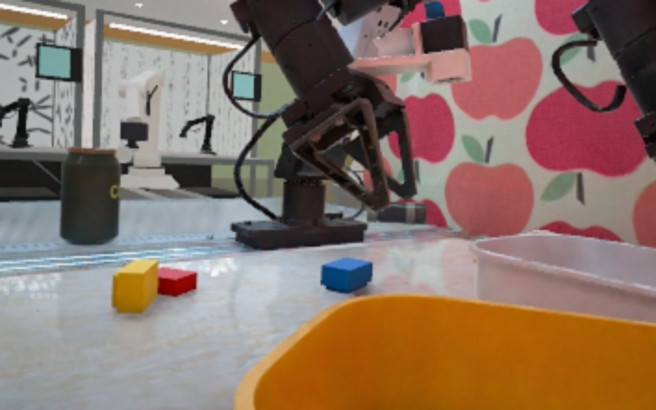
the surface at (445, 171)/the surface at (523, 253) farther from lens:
The surface at (445, 171)
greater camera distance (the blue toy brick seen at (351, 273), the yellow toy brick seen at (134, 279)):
The blue toy brick
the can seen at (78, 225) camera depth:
636 mm
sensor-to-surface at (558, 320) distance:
245 mm
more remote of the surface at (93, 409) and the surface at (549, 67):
The surface at (549, 67)
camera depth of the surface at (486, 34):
873 mm
